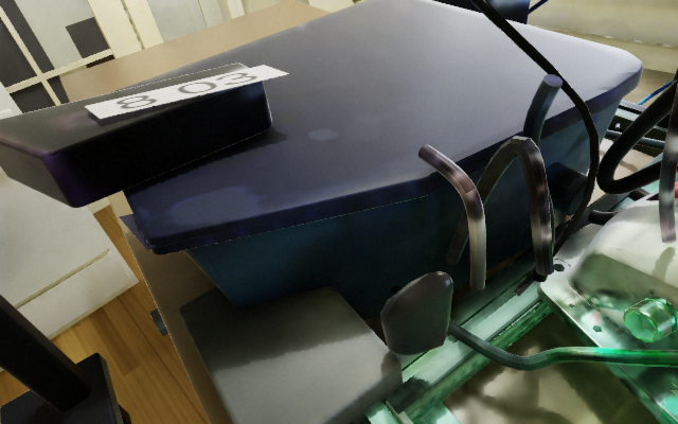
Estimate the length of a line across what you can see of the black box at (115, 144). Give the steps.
Physical span ≈ 19.9 cm
Endpoints: (4, 171), (268, 108)
Span in pixels = √((268 − 4)² + (171 − 108)²) = 271 px
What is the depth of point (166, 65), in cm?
94.5
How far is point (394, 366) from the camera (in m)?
0.28
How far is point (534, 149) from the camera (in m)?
0.21
